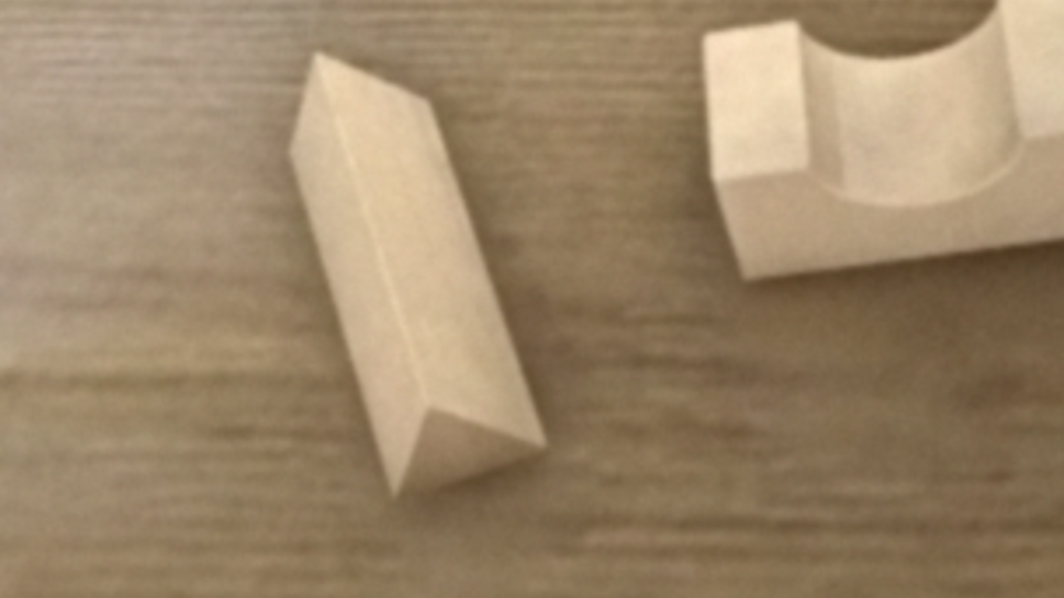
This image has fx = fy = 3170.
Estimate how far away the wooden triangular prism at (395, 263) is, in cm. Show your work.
Physical size ≈ 2.6 cm
Edges: (329, 286), (475, 237)
Size in the image = √((475 − 329)² + (286 − 237)²) = 154 px
Depth = focal length × physical size ÷ size in the image = 3170 × 2.6 ÷ 154 = 53.5 cm
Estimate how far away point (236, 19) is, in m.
0.577
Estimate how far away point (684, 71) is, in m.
0.538
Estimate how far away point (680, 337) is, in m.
0.506
